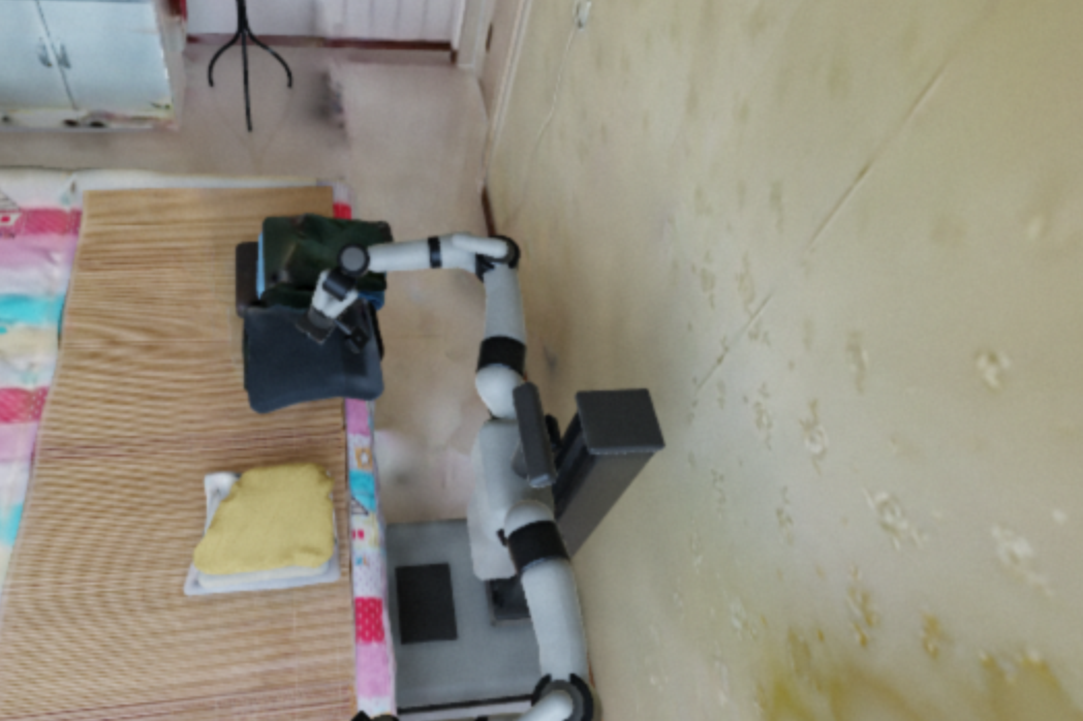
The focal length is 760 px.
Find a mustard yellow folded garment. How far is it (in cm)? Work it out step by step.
Location: (288, 494)
Edges: (213, 518), (332, 518)
Size in the image = 332 - 213 = 119 px
Physical size ≈ 25.8 cm
Depth = focal length * physical size / size in the image = 760 * 25.8 / 119 = 164.8 cm
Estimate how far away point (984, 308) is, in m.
0.834
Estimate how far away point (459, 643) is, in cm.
197.7
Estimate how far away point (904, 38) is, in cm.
93.3
